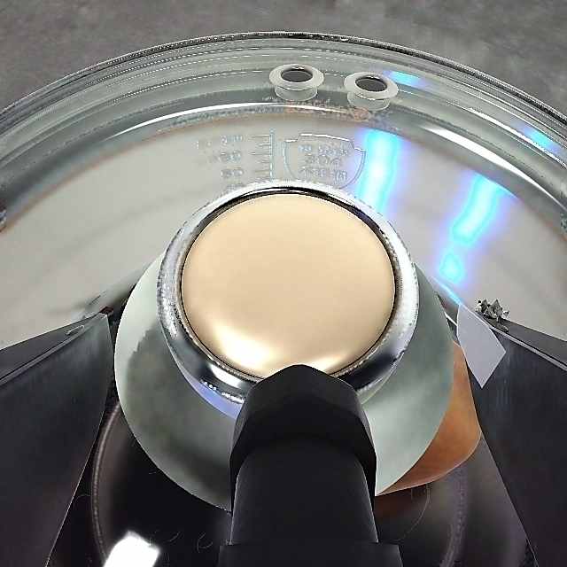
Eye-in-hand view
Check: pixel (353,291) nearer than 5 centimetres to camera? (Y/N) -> N.
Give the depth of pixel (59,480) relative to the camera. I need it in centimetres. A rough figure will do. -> It's about 10 centimetres away.
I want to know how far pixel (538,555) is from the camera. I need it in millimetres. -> 97 millimetres.
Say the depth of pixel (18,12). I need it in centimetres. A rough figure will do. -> It's roughly 42 centimetres from the lens.
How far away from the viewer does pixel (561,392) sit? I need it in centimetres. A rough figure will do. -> Pixel (561,392) sits about 9 centimetres away.
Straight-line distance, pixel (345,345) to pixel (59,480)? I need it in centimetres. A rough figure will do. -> It's about 5 centimetres.
